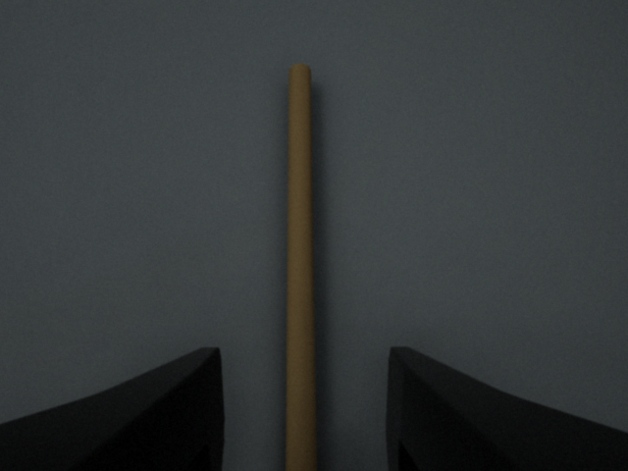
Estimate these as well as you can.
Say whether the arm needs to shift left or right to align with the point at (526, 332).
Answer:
right
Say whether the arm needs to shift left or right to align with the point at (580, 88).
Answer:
right
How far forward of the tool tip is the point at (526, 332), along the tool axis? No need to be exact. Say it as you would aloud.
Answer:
three centimetres
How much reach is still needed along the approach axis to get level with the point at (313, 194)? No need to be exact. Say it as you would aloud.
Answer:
five centimetres
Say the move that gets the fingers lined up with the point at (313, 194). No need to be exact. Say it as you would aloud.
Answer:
right zero centimetres, up one centimetre
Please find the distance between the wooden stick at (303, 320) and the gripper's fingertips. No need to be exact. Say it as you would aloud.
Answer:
two centimetres
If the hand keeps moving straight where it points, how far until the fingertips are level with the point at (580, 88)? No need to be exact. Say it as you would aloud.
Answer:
eight centimetres
